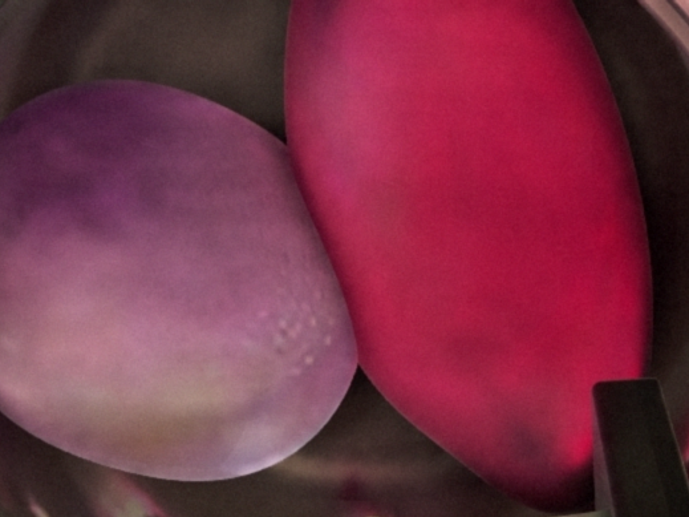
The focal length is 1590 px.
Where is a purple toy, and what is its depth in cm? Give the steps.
Location: (201, 359)
Edge pixels: (60, 87), (209, 481)
Size in pixels = √((209 − 60)² + (481 − 87)²) = 421 px
Real size ≈ 6.0 cm
Depth = focal length × real size ÷ size in pixels = 1590 × 6.0 ÷ 421 = 22.7 cm
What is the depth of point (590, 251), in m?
0.232
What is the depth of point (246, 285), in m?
0.222
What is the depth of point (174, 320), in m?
0.219
